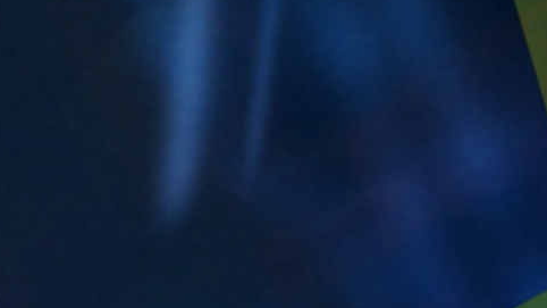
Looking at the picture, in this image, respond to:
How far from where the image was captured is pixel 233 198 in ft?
1.723

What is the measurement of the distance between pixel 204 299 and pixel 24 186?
0.161ft

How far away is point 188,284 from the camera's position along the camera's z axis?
533mm

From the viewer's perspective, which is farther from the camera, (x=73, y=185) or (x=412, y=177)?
(x=412, y=177)

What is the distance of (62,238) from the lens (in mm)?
514

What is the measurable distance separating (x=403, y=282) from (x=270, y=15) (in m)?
0.074

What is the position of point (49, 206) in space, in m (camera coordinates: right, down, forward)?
(-0.038, 0.009, 0.508)

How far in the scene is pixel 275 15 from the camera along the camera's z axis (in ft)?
1.656

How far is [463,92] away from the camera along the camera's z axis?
1.751ft

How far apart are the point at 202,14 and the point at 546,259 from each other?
0.343 ft

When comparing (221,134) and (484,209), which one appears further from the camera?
(484,209)

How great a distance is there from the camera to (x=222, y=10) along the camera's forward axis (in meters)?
0.499

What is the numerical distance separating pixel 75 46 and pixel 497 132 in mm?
91

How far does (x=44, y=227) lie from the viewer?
20.11 inches

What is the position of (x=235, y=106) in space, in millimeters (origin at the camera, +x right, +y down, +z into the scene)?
(-7, -8, 513)

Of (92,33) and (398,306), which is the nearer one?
(92,33)

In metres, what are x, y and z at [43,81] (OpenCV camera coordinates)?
(-0.038, -0.012, 0.492)

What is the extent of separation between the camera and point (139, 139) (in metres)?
0.508

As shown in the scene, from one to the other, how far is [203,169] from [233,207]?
0.46 inches

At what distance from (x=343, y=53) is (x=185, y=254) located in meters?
0.046

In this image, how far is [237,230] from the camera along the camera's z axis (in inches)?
20.86
